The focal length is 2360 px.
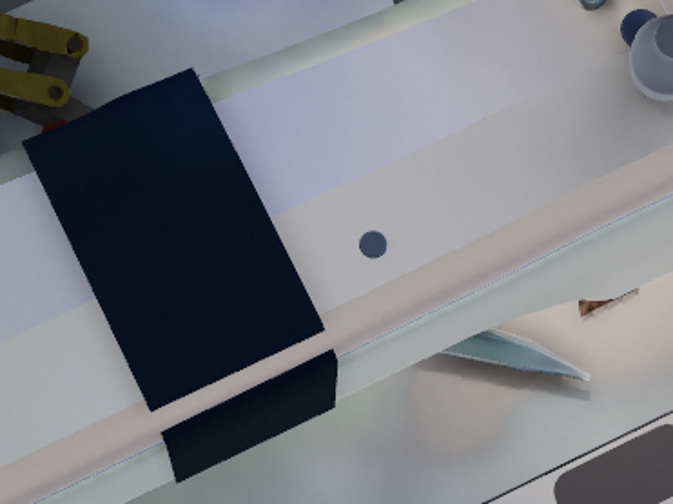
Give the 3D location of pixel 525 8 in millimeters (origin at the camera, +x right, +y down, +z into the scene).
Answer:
(55, -72, 693)

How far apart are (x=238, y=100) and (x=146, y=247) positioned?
51 mm

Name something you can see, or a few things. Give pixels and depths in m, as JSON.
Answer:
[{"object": "scissors", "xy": [488, 339], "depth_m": 0.885}]

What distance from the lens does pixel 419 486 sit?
2.888 feet

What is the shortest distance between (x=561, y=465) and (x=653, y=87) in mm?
249

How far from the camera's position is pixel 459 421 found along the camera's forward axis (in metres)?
0.89

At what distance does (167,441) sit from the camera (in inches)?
26.36

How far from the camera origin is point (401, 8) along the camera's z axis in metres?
0.69

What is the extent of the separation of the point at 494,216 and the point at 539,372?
217mm

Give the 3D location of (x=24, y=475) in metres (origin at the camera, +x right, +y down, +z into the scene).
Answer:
(-0.086, 0.062, 0.660)

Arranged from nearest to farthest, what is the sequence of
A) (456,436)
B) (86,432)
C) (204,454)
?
(86,432) < (204,454) < (456,436)

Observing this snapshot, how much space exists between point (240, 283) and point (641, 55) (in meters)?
0.13

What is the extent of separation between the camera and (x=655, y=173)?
0.68 meters

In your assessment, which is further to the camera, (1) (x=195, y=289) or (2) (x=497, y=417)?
(2) (x=497, y=417)

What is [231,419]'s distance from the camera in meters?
0.68

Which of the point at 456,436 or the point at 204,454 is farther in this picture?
the point at 456,436

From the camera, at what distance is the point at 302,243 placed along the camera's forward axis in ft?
2.21

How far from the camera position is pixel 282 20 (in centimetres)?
92.5
